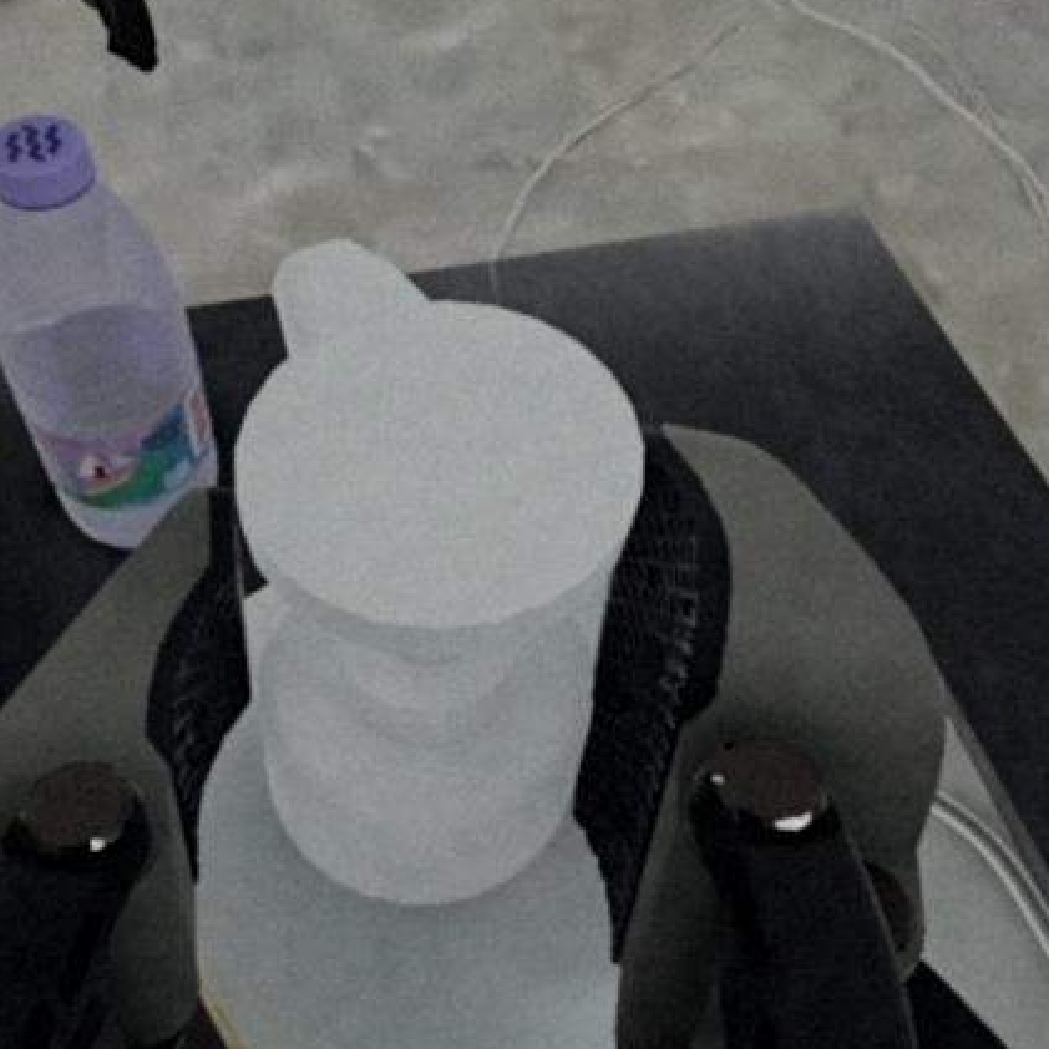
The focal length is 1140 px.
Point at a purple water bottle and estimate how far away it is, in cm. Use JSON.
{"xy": [66, 287], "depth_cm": 38.7}
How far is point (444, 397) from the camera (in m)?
0.095
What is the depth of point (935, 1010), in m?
0.087
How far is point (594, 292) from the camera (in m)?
0.608
